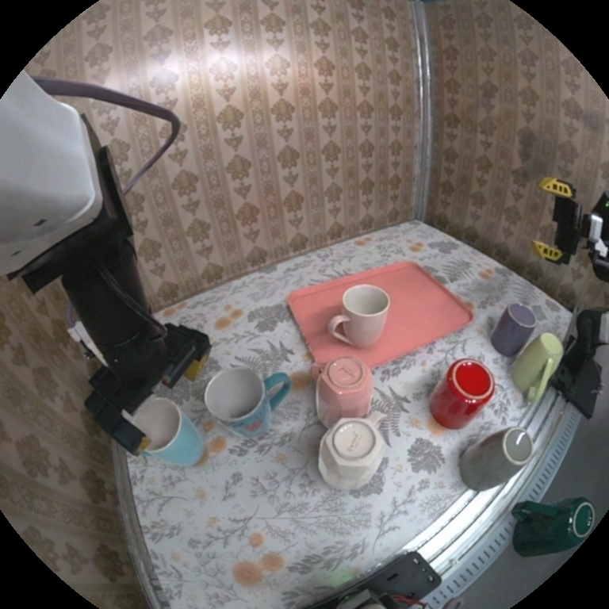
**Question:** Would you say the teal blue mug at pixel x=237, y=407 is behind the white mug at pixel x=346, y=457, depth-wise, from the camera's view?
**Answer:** Yes.

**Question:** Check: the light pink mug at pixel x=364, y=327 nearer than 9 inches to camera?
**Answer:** No.

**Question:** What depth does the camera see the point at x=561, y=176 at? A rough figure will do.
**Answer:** It's roughly 15 inches from the lens.

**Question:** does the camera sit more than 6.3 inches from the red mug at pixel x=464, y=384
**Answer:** Yes.

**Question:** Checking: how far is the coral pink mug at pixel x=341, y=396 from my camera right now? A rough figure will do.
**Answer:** Roughly 11 inches from the viewpoint.

